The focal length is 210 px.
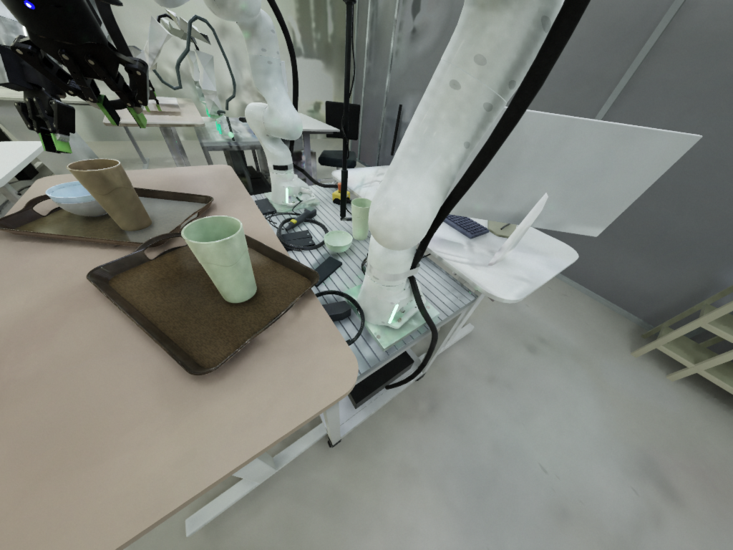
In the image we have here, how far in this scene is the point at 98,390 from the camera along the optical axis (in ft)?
1.023

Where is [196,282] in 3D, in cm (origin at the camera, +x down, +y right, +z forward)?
(1.7, -37.9, 47.4)

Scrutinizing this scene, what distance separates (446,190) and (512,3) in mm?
188

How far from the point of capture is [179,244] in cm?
56.7

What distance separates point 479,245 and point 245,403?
3.019 ft

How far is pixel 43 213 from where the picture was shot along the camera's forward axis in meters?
0.603

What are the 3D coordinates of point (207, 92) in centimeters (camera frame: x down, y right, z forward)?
(-147.2, -128.1, 171.7)

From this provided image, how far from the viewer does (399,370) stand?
1.066 m

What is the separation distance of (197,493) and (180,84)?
2423 mm

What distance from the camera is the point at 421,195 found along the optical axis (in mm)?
315

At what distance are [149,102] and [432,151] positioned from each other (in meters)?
2.574

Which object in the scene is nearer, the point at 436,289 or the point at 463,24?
the point at 463,24

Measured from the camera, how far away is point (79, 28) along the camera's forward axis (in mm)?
267

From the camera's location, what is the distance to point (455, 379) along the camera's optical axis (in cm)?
129.2

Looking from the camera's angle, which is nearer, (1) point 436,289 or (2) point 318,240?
(1) point 436,289

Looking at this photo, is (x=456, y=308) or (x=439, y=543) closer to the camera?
(x=456, y=308)

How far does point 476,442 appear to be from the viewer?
1067 mm
